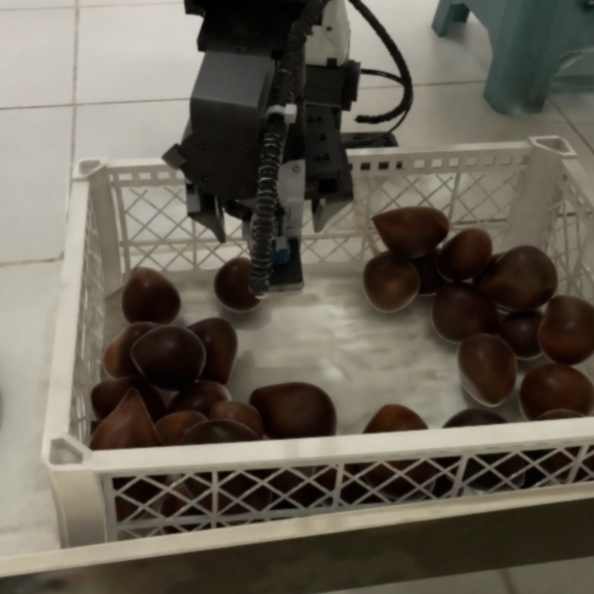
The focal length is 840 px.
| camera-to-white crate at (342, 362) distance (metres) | 0.70 |
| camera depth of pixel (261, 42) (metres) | 0.45 |
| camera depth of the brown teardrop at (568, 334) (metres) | 0.63 |
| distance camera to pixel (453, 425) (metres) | 0.54 |
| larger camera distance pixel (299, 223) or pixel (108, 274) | pixel (108, 274) |
